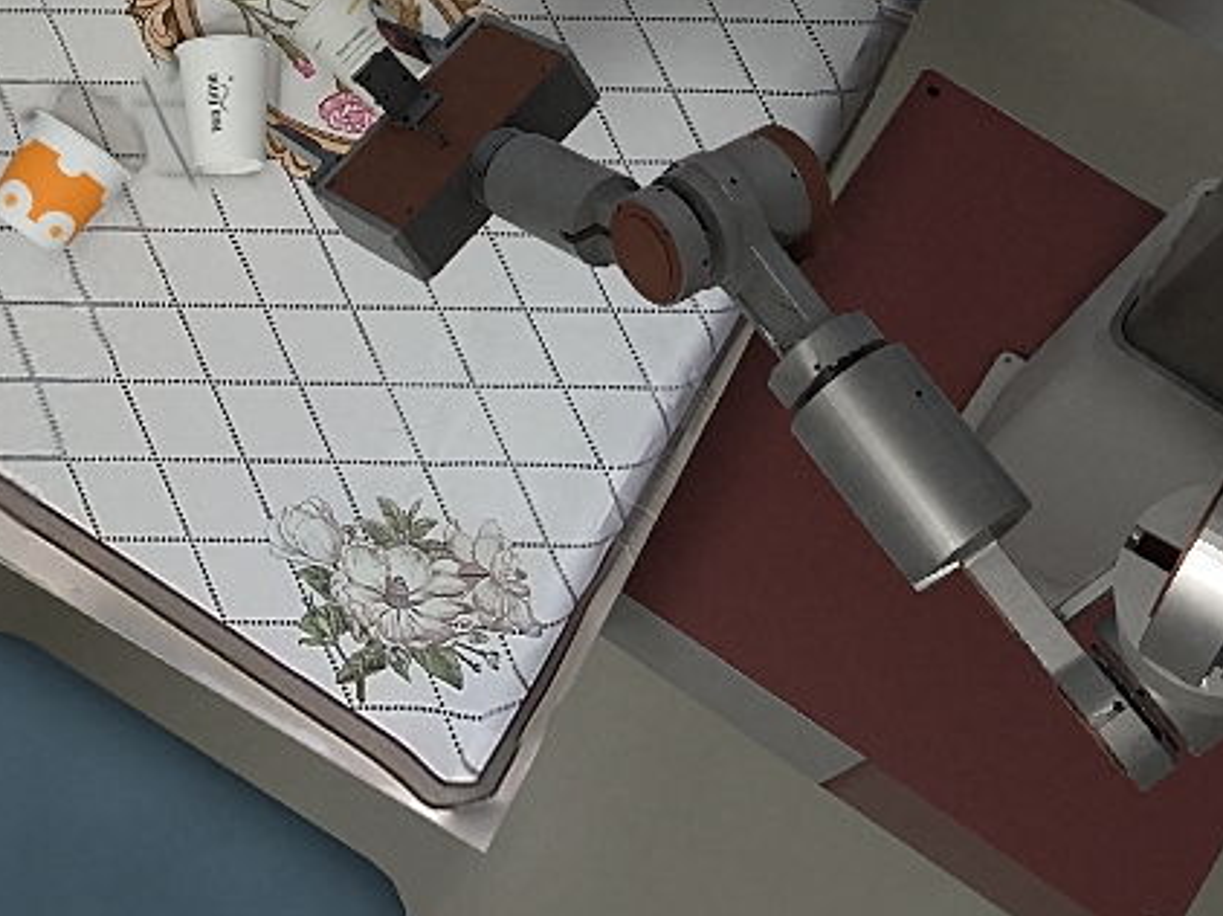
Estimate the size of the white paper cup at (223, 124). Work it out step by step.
Physical span ~ 10.5 cm
Edges: (223, 35), (223, 173)
Span in the image = 173 - 35 = 138 px
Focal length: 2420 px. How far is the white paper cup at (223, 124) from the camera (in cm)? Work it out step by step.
Distance = focal length * physical span / span in the image = 2420 * 10.5 / 138 = 184.1 cm
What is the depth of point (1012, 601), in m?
1.174
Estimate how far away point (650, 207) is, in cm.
124.3
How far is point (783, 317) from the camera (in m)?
1.258
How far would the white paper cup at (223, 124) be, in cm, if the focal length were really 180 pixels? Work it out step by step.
Distance = focal length * physical span / span in the image = 180 * 10.5 / 138 = 13.7 cm
